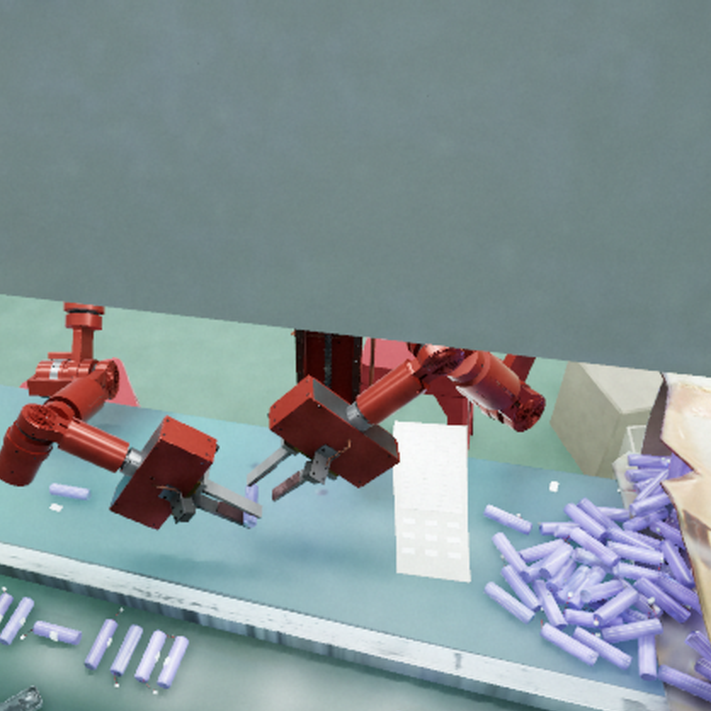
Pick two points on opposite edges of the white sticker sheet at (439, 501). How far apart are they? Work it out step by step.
Real size ≈ 11.0 cm
Endpoints: (394, 503), (467, 500)
Apparent size = √((467 − 394)² + (503 − 500)²) = 73 px
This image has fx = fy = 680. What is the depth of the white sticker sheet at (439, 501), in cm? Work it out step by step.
Depth = focal length × real size ÷ apparent size = 680 × 11.0 ÷ 73 = 102.5 cm
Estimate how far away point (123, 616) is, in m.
0.969
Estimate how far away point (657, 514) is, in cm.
96.9
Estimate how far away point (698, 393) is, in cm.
89.8
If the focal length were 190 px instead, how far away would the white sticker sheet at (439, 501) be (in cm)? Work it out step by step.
Depth = focal length × real size ÷ apparent size = 190 × 11.0 ÷ 73 = 28.6 cm
